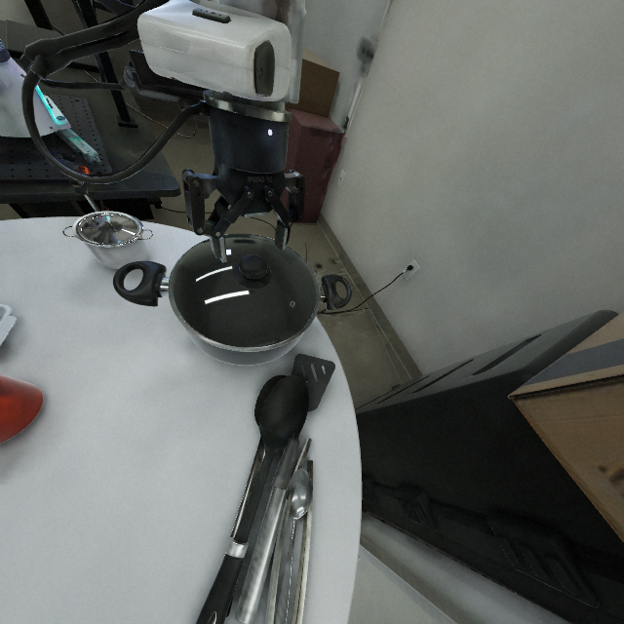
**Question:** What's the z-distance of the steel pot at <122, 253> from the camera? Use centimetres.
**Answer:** About 39.7 centimeters

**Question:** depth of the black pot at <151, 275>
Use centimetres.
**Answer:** About 31.6 centimeters

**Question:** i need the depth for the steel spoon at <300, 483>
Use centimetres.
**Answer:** About 30.4 centimeters

